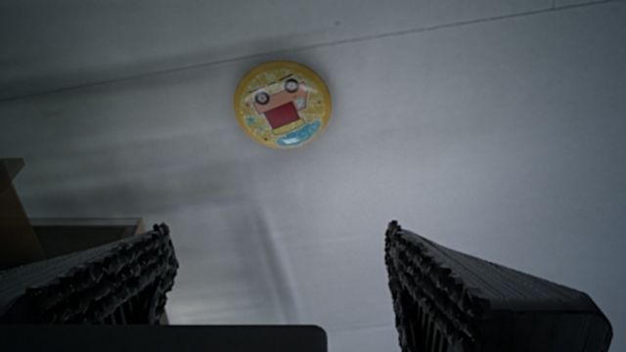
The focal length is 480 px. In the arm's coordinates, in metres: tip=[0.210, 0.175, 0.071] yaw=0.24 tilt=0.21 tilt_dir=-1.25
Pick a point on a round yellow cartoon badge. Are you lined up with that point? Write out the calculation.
Round yellow cartoon badge: at (273, 99)
Where the gripper would land: (287, 129)
Gap right in the image ~ -0.005 m
Gap up in the image ~ 0.016 m
Image right, in the arm's axes = (cos(yaw), sin(yaw)) = (cos(0.24), sin(0.24)) = (0.971, 0.238)
Image up, in the arm's axes = (-sin(yaw), cos(yaw)) = (-0.238, 0.971)
Move = gap right * image right + gap up * image up = -0.005 * (0.971, 0.238) + 0.016 * (-0.238, 0.971) = (-0.009, 0.014) m
Goal = tip + move = (0.210, 0.175) + (-0.009, 0.014) = (0.201, 0.189) m
Distance to move = sqrt((-0.009)**2 + 0.014**2) = 0.017 m
Lined up (within 0.02 m)? 0.017 < 0.02, so yes
